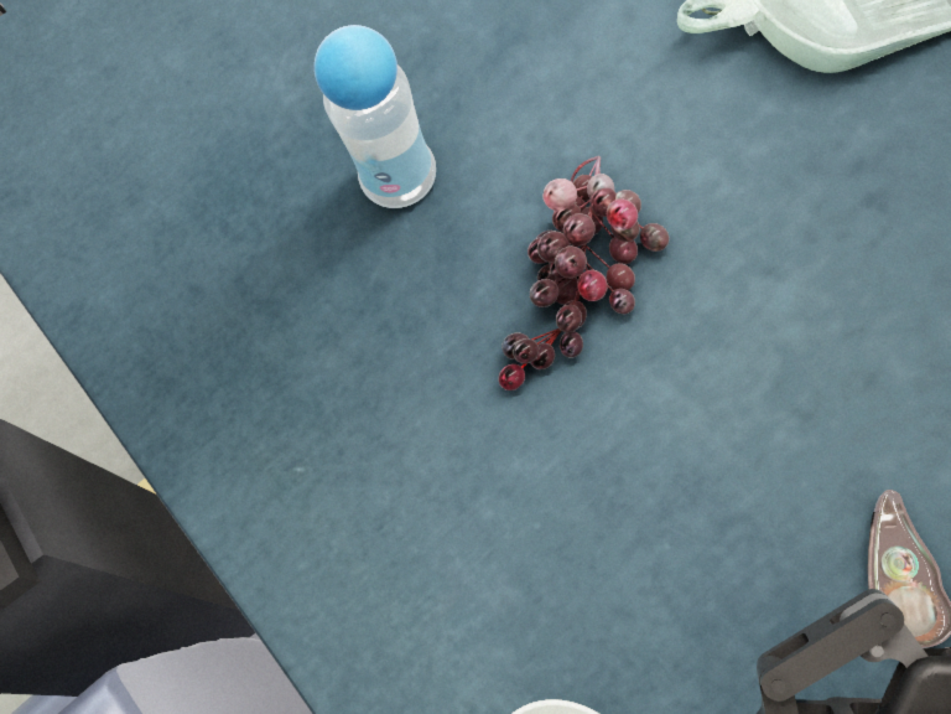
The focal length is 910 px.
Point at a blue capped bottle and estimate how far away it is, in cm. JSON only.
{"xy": [401, 149], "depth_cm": 60.6}
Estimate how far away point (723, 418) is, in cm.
57.5
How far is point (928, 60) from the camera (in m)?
0.648
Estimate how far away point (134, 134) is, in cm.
72.7
